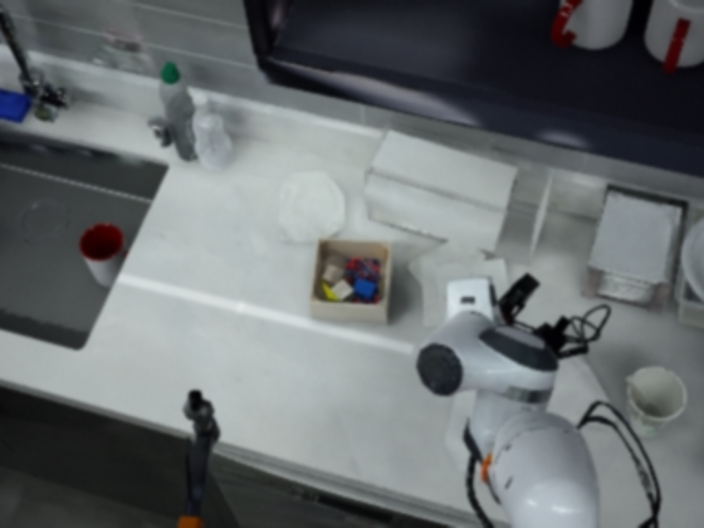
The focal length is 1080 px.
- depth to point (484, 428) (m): 1.41
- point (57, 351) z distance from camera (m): 1.87
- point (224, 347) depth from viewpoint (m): 1.86
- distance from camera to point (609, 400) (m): 1.77
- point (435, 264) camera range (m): 1.91
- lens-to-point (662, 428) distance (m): 1.74
